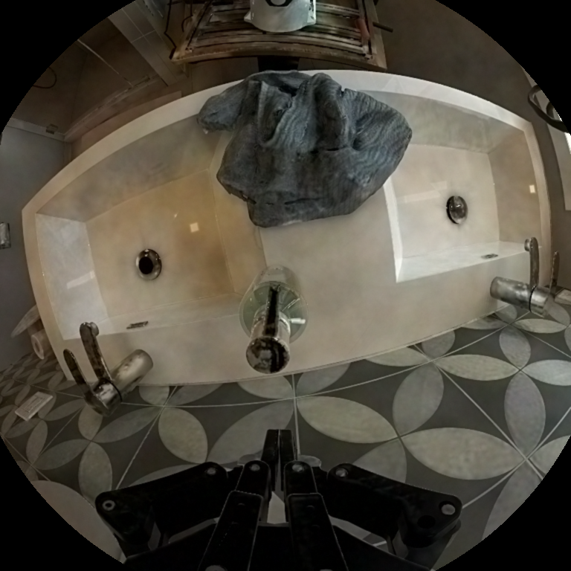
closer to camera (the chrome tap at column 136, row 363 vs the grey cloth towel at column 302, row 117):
The grey cloth towel.
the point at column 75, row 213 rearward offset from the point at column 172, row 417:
79 mm.
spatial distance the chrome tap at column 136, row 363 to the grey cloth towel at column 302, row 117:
444 mm.
